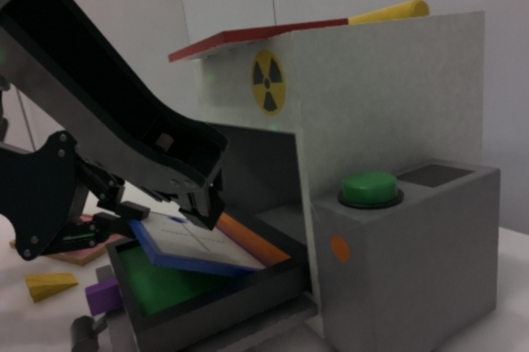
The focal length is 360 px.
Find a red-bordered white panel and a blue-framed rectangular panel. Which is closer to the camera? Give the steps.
Red-bordered white panel: at (222, 41), depth ≈ 18.0 cm
Blue-framed rectangular panel: at (183, 245), depth ≈ 21.4 cm
Compare the depths: 18.0 < 21.4
Answer: red-bordered white panel
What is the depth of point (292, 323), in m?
0.20
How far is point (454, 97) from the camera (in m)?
0.23
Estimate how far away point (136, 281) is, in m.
0.23
